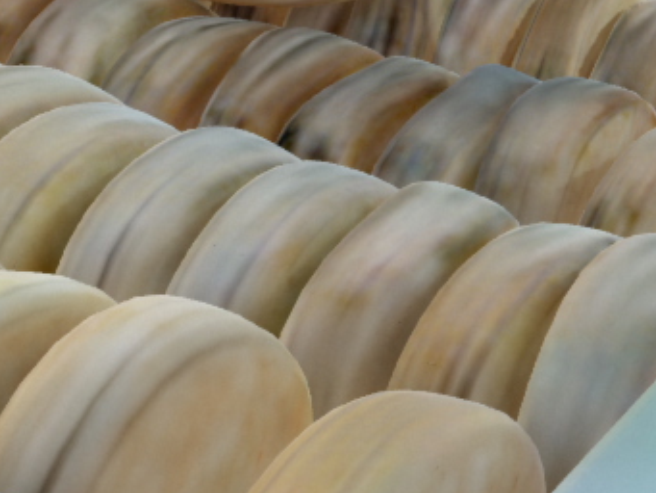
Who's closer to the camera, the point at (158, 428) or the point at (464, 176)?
The point at (158, 428)
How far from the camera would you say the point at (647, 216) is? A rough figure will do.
About 14 inches
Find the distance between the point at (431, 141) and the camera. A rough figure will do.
About 15 inches
